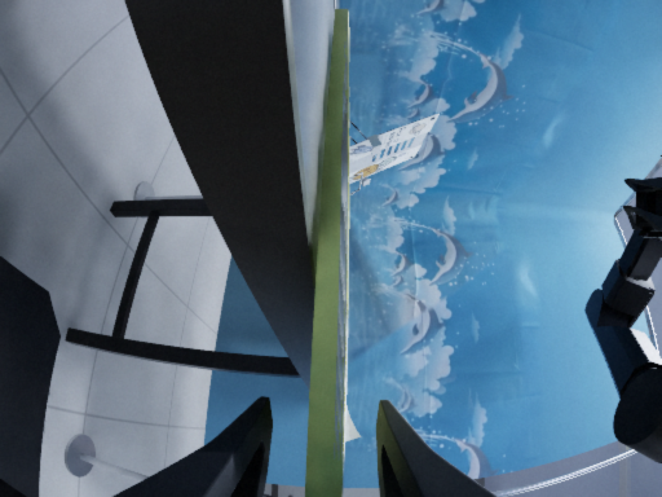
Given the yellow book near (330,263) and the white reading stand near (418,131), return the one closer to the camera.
The yellow book
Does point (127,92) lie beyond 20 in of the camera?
Yes
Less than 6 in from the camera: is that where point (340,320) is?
Yes
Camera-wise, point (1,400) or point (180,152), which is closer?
Point (1,400)
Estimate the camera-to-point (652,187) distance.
About 13.6 in
